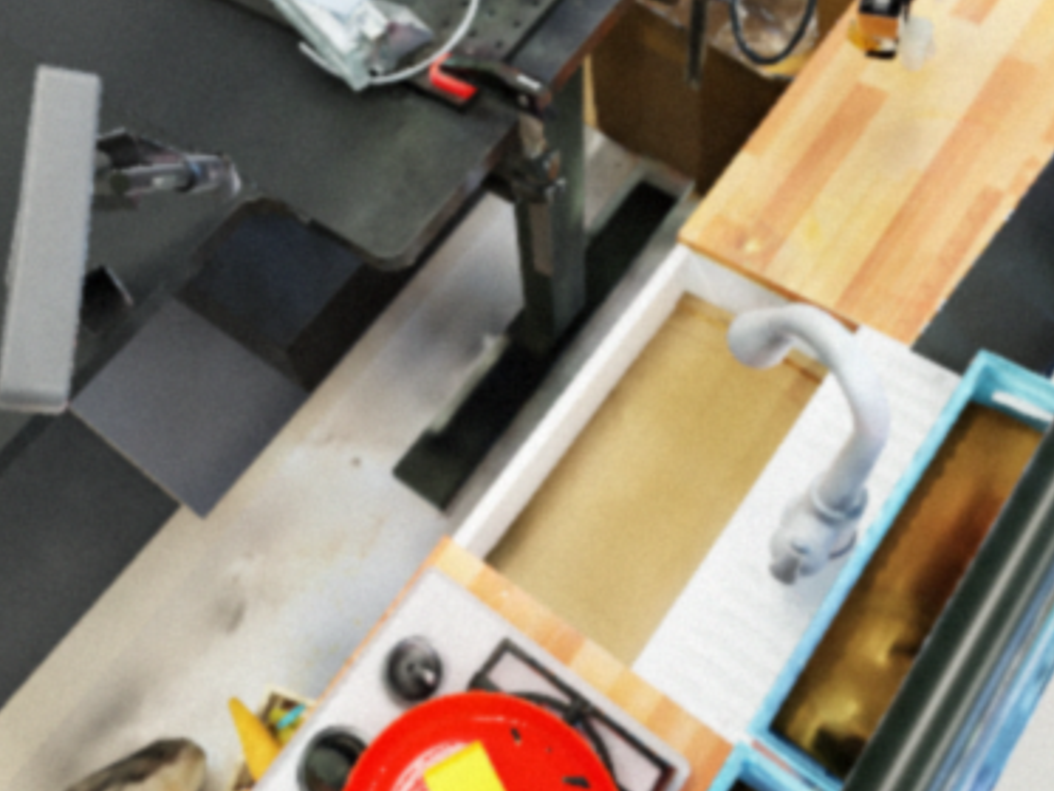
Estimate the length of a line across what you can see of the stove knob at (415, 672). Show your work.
True size ~ 3.9 cm
Edges: (387, 672), (442, 672)
Apparent size = 442 - 387 = 55 px
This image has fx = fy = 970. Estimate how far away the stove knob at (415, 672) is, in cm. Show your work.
Depth = focal length * true size / apparent size = 970 * 3.9 / 55 = 68.8 cm
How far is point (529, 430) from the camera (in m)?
1.372
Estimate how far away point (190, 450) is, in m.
1.447
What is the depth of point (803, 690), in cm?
52.2
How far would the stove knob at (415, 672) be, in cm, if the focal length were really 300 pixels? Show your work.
Depth = focal length * true size / apparent size = 300 * 3.9 / 55 = 21.3 cm
